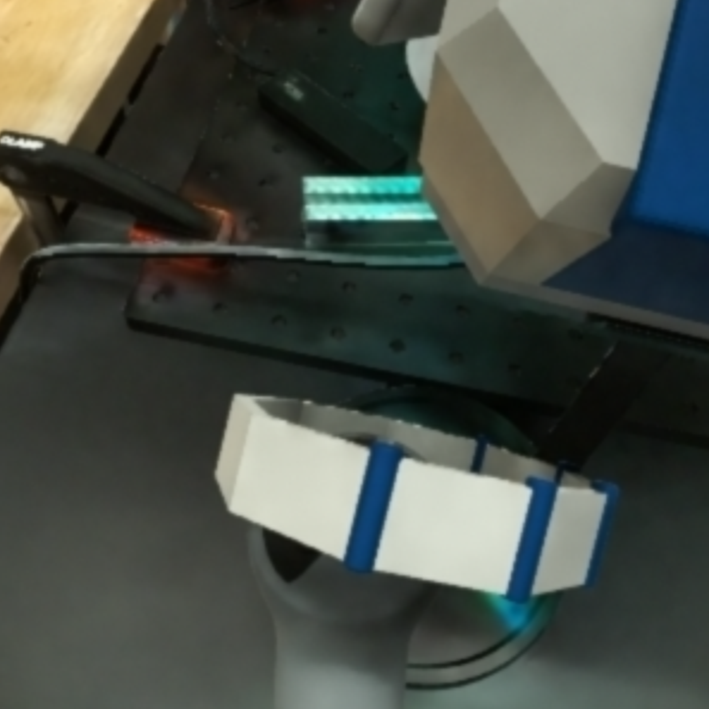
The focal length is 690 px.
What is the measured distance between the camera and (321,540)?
124 millimetres

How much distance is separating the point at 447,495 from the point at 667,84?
0.242 feet

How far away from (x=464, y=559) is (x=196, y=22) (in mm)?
387

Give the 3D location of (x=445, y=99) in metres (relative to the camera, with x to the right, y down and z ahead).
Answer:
(0.017, -0.045, 0.124)

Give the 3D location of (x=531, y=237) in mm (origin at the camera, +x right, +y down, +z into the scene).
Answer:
(33, -21, 125)

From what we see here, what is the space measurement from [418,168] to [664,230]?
0.849 ft

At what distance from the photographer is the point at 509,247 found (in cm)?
13.8

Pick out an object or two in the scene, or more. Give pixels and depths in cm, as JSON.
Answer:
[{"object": "white angular gadget", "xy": [349, 492], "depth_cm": 12.2}]

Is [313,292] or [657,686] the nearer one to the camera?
[657,686]

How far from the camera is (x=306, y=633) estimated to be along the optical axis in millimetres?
162

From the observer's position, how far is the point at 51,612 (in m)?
0.232

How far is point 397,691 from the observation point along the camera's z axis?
0.172m

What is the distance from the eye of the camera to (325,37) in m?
0.402

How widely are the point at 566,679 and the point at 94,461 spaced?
0.622ft

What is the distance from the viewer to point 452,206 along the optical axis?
0.164m

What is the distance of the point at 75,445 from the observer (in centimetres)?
26.6
